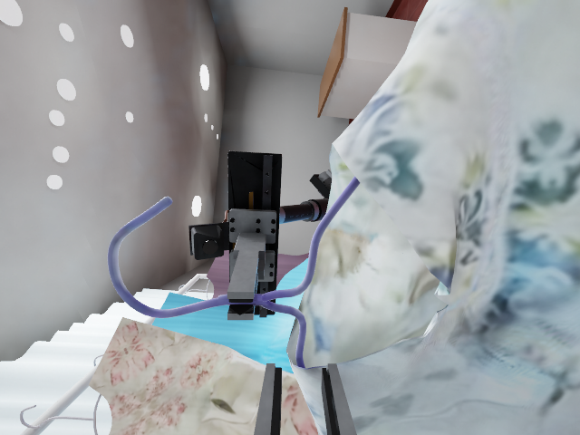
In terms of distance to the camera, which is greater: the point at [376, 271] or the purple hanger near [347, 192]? The point at [376, 271].
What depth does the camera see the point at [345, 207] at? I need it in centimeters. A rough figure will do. Roughly 17 cm.
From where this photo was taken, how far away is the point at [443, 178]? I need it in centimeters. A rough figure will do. Roughly 9 cm.
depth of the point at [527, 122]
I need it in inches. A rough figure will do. Roughly 3 in.
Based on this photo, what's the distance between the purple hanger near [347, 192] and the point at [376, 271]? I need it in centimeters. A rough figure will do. Roughly 7 cm.
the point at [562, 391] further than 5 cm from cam Yep.
